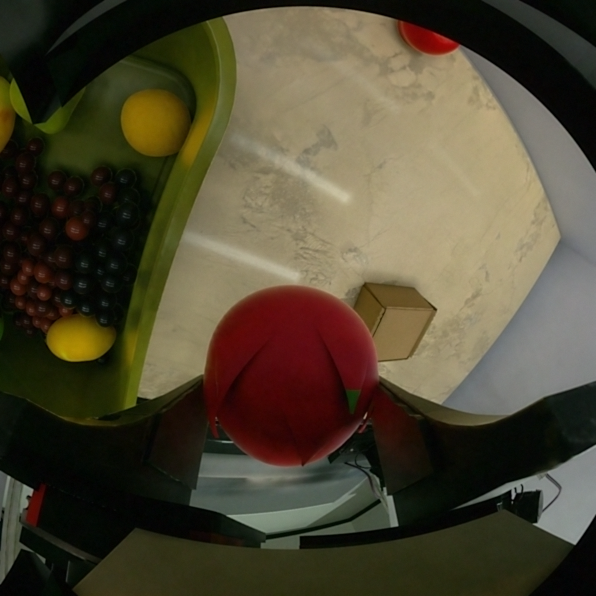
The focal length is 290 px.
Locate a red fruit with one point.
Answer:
[281, 373]

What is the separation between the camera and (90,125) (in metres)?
0.20

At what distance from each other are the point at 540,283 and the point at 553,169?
44.8 centimetres

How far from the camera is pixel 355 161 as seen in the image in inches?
12.63

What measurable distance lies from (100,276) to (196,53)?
0.20 metres

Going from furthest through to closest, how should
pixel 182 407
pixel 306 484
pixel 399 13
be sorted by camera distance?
pixel 306 484 → pixel 182 407 → pixel 399 13

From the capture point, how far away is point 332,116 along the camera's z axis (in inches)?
11.12

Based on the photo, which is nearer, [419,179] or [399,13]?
[399,13]

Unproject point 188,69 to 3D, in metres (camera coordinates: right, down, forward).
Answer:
(-0.091, -0.190, 0.177)

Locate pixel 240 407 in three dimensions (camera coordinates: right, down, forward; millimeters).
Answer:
(-22, 42, 106)

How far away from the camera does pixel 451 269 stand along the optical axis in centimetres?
48.0

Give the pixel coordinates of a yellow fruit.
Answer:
[166, 128]

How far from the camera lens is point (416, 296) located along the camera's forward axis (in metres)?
0.44

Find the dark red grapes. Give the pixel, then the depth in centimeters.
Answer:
[26, 199], 18.1 centimeters

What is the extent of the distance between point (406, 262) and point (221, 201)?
0.961 ft

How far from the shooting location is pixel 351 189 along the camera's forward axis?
34.0 cm

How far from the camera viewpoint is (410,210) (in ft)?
1.26

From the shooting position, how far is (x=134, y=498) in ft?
0.09

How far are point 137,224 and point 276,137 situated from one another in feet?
0.56

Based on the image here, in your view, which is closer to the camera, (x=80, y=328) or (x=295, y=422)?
(x=295, y=422)
